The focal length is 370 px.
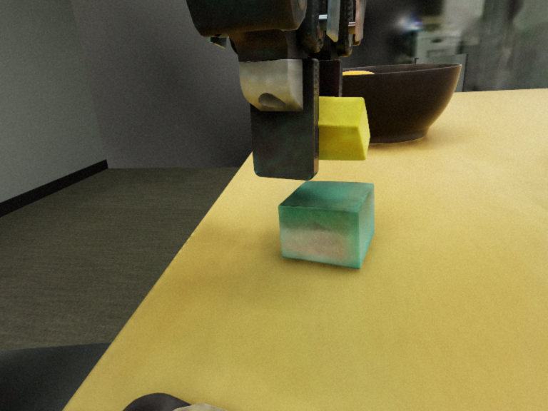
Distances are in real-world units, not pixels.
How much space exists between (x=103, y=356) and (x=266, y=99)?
0.091 metres

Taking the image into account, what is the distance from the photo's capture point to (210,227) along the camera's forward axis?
0.193m

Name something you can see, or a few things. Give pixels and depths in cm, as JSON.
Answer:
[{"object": "yellow block", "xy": [341, 126], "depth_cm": 11.8}, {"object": "teal block", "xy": [342, 212], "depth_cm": 13.9}]

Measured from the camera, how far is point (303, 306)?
126 mm

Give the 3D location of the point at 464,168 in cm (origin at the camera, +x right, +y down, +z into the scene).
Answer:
(14.0, -2.8, 27.0)

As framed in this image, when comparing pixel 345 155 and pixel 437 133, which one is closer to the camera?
pixel 345 155

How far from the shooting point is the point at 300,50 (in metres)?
0.108

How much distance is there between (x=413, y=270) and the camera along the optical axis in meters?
0.144

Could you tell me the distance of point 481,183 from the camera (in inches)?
9.27

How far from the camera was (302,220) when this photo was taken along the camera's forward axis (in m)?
0.147

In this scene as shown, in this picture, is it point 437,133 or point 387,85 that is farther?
point 437,133

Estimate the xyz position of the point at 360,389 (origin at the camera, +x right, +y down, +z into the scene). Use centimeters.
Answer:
(2.2, 4.6, 9.3)

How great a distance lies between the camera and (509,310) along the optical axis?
118 millimetres

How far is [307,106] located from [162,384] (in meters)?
0.090

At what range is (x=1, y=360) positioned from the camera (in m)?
0.230

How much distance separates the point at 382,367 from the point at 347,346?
1.1 cm

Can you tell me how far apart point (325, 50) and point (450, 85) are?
24.6 centimetres

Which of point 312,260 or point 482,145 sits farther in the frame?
point 482,145
